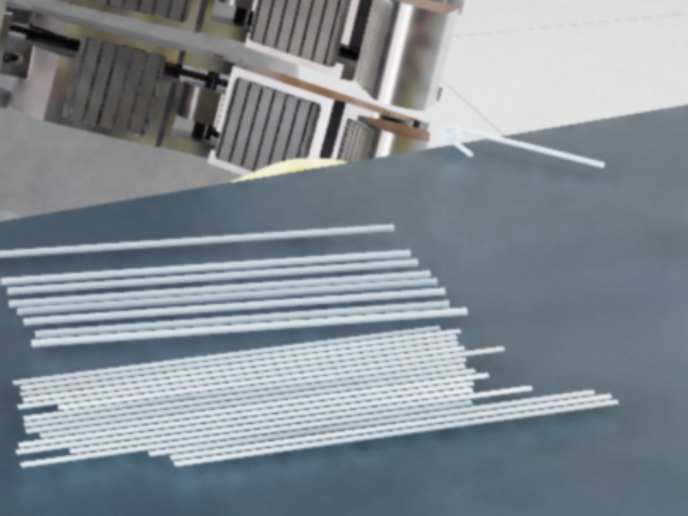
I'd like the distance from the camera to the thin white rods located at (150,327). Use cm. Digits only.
46.4
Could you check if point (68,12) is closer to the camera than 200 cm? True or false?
True
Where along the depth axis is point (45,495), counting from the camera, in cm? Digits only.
41.0
